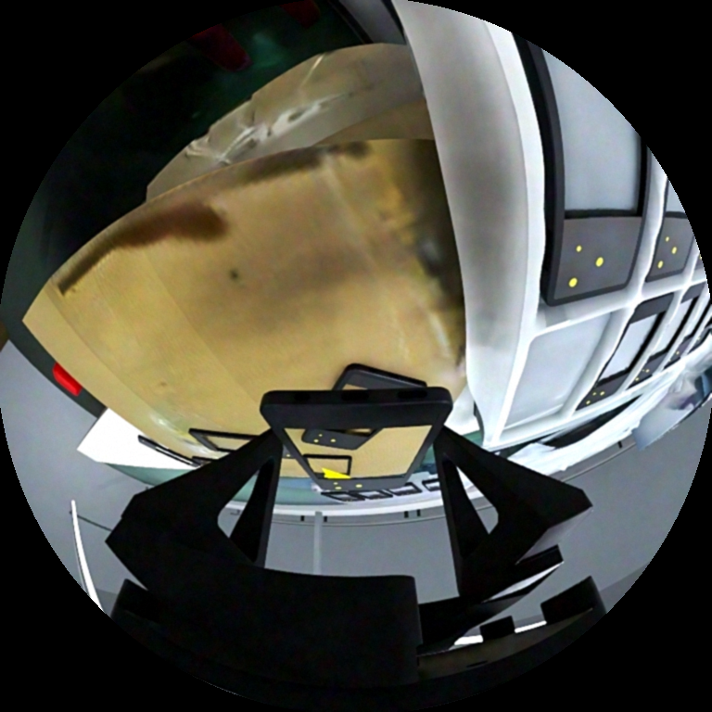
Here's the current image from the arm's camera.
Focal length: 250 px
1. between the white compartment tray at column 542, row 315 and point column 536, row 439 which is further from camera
point column 536, row 439
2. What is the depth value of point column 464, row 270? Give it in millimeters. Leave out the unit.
96
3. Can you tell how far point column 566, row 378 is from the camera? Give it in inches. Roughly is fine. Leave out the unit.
6
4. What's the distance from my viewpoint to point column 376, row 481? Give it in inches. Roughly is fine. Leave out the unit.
7
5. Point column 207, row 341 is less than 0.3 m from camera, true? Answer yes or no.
Yes
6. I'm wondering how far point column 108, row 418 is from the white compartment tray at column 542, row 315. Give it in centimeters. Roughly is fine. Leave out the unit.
70
